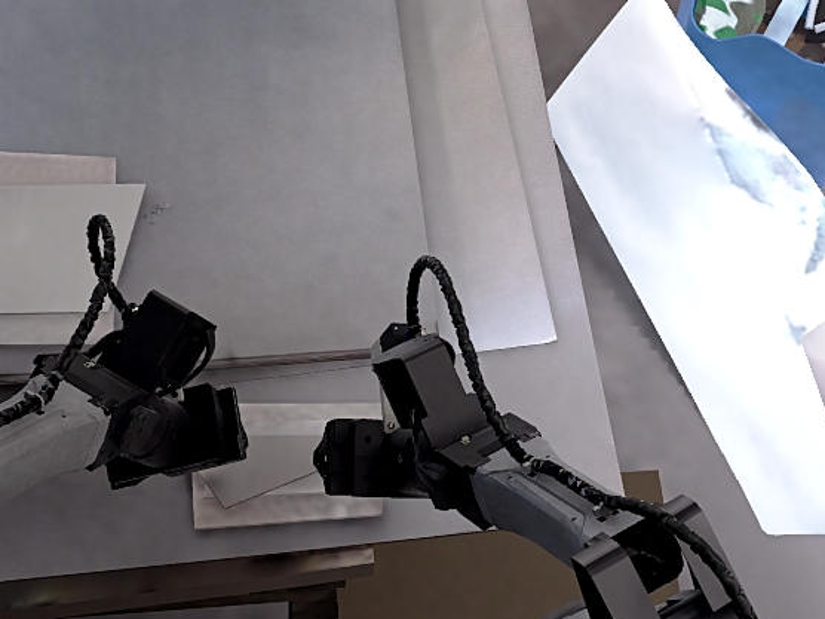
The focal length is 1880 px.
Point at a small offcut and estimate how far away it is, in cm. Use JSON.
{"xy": [284, 429], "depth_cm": 170.1}
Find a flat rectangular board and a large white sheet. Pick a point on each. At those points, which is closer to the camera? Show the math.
Flat rectangular board: pixel (312, 509), depth: about 166.8 cm
Large white sheet: pixel (668, 211), depth: about 283.9 cm
Comparison: 166.8 < 283.9
Closer to the camera: flat rectangular board
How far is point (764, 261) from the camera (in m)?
2.832
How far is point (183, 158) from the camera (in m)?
1.825
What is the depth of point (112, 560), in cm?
163.4
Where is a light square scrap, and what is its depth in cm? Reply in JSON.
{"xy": [61, 169], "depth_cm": 180.1}
